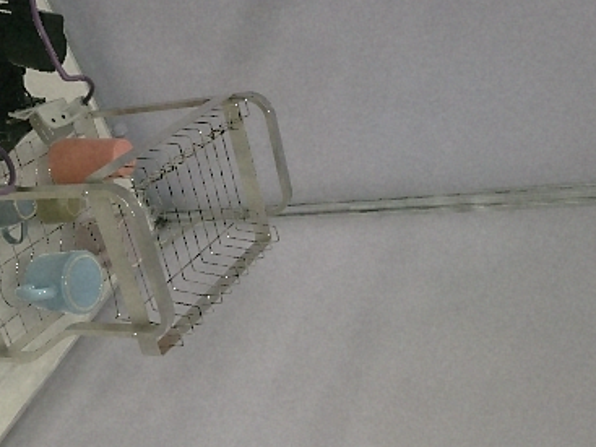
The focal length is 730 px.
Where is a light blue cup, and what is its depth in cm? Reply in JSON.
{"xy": [69, 290], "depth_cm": 114.3}
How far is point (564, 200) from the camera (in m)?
1.211
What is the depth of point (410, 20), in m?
1.141
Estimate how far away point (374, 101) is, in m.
1.258
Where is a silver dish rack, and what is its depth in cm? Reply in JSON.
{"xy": [106, 195], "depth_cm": 83.7}
